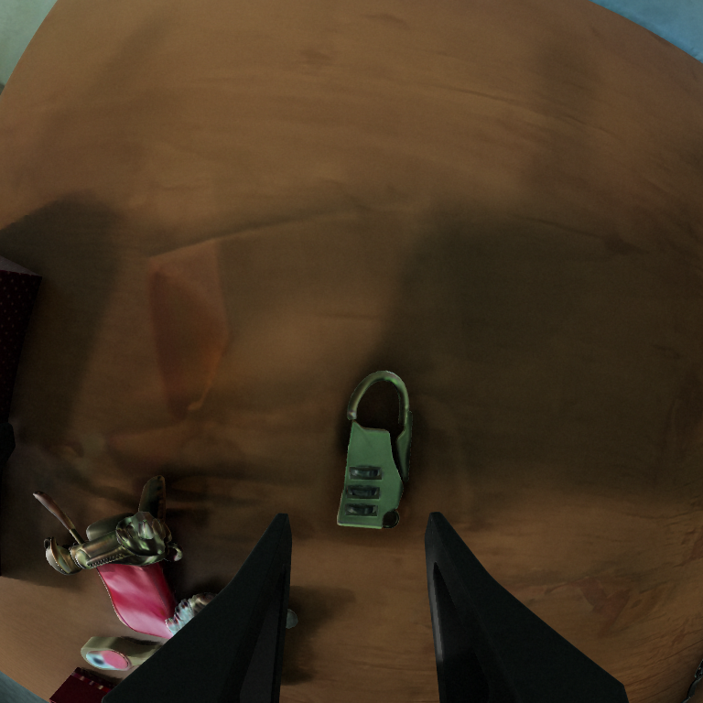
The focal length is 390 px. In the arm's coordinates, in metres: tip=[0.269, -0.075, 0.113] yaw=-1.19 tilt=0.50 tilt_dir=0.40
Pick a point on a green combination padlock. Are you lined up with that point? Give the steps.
Green combination padlock: pixel (364, 459)
Going straight down, the gripper lands at: (357, 502)
Gap right in the picture ≈ 0.001 m
Gap up in the picture ≈ 0.017 m
Picture right, in the arm's axes = (cos(yaw), sin(yaw)) = (cos(-1.19), sin(-1.19)) = (0.372, -0.928)
Picture up, in the arm's axes = (-sin(yaw), cos(yaw)) = (0.928, 0.372)
Move = gap right * picture right + gap up * picture up = 0.001 * (0.372, -0.928) + 0.017 * (0.928, 0.372) = (0.016, 0.005) m
Target = tip + move = (0.269, -0.075) + (0.016, 0.005) = (0.285, -0.070) m
Length of the move = sqrt(0.016^2 + 0.005^2) = 0.017 m
Lined up (within 0.02 m)? 0.017 < 0.02, so yes
